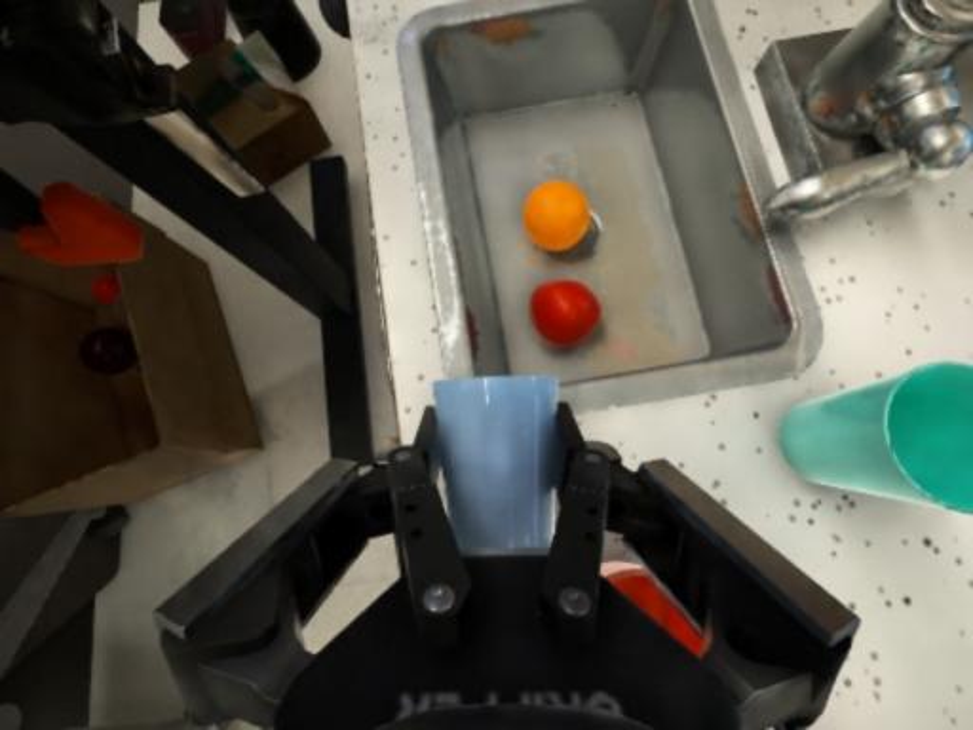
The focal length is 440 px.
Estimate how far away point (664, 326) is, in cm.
28.7
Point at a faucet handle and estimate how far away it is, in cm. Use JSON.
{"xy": [924, 118], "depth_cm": 18.1}
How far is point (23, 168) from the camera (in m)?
0.911
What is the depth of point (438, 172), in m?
0.240
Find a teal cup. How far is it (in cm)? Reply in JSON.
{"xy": [928, 455], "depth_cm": 17.3}
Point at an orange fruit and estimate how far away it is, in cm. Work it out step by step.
Position in the image: (565, 227)
Edges: (555, 181), (555, 250)
Size in pixels = 250 - 181 = 69 px
Real size ~ 4.1 cm
Depth = focal length * real size / size in pixels = 440 * 4.1 / 69 = 26.1 cm
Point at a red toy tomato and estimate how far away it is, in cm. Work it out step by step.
Position in the image: (563, 314)
Edges: (530, 312), (602, 312)
Size in pixels = 602 - 530 = 72 px
Real size ~ 4.3 cm
Depth = focal length * real size / size in pixels = 440 * 4.3 / 72 = 26.3 cm
